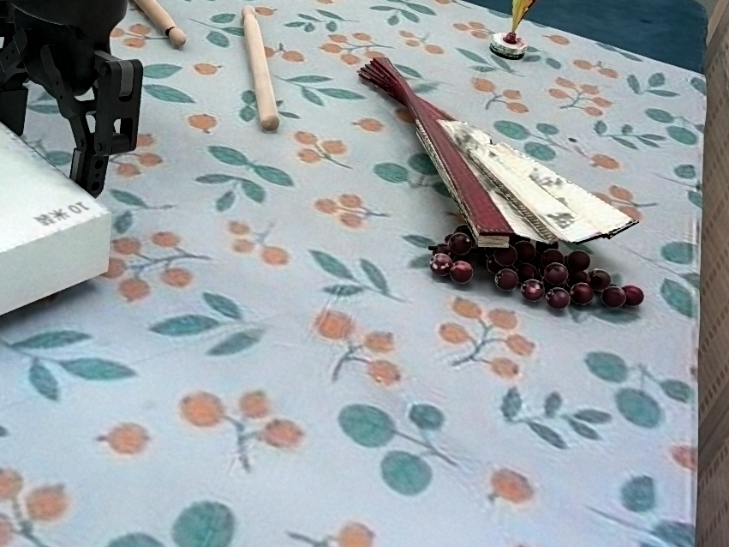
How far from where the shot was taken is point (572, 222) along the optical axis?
2.408 feet

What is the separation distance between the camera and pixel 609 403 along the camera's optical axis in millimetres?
644

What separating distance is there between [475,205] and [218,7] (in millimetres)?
449

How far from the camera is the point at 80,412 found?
1.777 feet

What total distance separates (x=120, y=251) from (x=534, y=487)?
31.8cm

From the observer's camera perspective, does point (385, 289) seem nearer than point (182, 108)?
Yes

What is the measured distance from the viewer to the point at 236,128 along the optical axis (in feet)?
2.713

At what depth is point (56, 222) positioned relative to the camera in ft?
1.877

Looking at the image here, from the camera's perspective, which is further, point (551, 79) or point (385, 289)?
point (551, 79)

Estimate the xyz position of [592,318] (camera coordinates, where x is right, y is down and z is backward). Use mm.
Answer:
(167, 33, -714)

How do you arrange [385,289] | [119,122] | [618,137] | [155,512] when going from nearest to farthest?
[155,512], [385,289], [119,122], [618,137]

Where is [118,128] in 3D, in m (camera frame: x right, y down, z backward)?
(-0.204, -0.120, -0.788)

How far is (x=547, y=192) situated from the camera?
783 mm

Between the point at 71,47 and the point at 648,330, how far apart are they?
449 millimetres

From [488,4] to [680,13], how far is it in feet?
0.946

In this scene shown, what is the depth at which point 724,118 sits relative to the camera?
4.162 ft

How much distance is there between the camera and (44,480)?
500mm

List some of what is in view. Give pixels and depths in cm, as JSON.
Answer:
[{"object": "wooden stick", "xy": [260, 65], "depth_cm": 89.3}, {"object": "feather-like ornament", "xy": [511, 49], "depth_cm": 105.2}]
